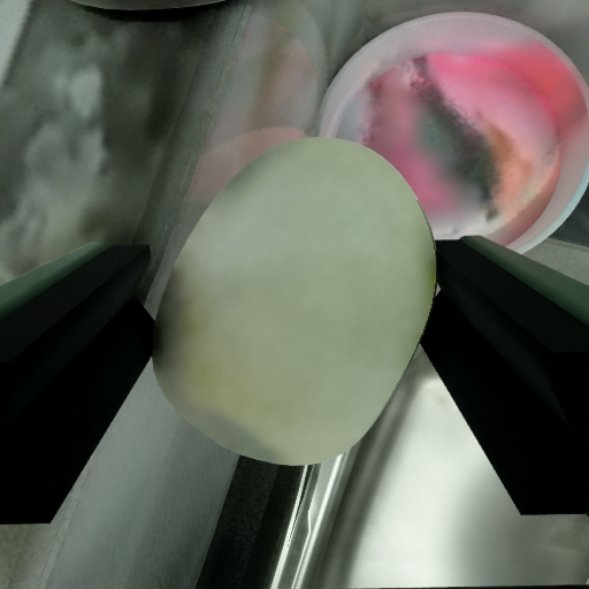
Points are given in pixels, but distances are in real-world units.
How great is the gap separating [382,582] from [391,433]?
5.16 inches

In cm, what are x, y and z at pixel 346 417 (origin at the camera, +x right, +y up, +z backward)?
(0.9, -2.2, -8.3)

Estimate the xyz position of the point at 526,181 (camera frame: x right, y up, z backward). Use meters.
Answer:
(0.105, 0.051, -0.209)

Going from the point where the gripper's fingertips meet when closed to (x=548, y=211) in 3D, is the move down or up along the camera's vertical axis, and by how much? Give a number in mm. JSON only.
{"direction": "up", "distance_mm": 34}

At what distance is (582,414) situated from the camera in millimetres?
49

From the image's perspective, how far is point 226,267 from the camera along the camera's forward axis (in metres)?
0.089

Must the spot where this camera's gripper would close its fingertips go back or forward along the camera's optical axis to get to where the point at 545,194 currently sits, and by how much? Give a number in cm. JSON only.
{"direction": "forward", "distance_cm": 10.3}

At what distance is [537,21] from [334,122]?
0.098m

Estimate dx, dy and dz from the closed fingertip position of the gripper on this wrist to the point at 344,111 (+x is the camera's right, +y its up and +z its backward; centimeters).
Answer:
(2.6, 8.7, -12.2)

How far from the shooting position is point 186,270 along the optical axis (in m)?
0.091

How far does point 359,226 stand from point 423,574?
0.431 m

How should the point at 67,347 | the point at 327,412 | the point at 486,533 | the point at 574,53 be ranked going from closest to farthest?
the point at 67,347 → the point at 327,412 → the point at 574,53 → the point at 486,533

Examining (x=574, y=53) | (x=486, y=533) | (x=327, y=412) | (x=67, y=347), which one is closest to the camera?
(x=67, y=347)

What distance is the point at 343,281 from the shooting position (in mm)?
84

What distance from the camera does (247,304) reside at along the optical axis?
8.7 cm

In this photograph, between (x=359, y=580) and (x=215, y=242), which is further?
(x=359, y=580)

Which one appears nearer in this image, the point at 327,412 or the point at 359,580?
the point at 327,412

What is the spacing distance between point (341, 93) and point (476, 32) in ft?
0.213

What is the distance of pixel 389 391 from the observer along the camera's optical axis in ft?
0.275

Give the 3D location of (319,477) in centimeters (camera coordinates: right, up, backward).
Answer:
(1.4, -10.3, -25.9)

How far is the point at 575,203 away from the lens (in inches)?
7.20

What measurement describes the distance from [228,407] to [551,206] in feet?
0.574

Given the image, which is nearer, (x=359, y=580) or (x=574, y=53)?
(x=574, y=53)

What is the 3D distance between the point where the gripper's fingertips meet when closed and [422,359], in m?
0.348

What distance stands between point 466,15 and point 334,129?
7.3cm

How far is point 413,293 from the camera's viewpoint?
0.271 ft

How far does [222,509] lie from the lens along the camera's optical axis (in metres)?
0.267
